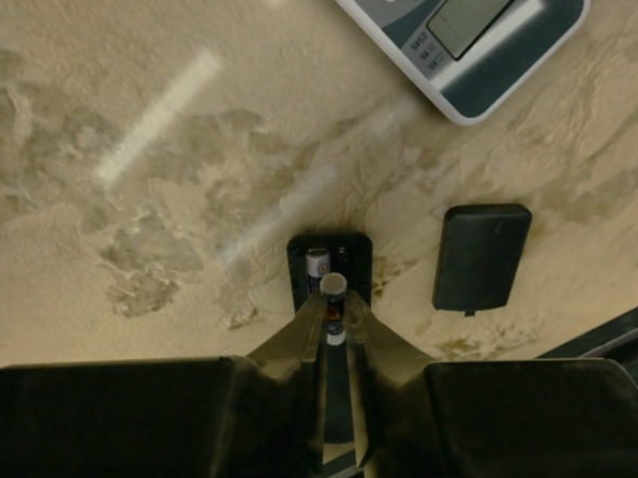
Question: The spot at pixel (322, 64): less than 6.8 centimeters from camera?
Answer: No

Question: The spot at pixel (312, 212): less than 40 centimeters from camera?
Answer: Yes

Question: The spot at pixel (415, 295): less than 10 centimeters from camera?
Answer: No

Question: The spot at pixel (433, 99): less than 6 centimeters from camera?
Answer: No

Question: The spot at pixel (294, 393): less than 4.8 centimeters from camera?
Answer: No

